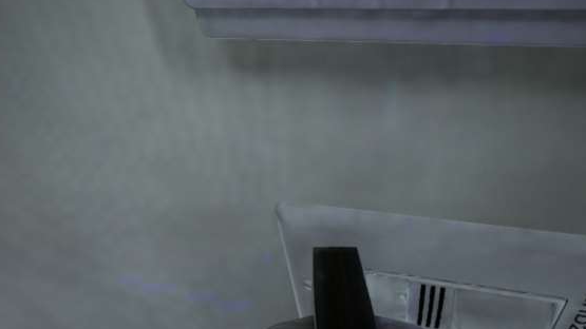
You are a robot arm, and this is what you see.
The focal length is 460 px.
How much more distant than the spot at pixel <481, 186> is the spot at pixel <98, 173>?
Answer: 4.4 centimetres more distance.
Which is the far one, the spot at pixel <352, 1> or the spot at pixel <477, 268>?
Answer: It's the spot at pixel <477, 268>.
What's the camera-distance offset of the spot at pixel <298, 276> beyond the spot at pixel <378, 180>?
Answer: 3.6 centimetres.
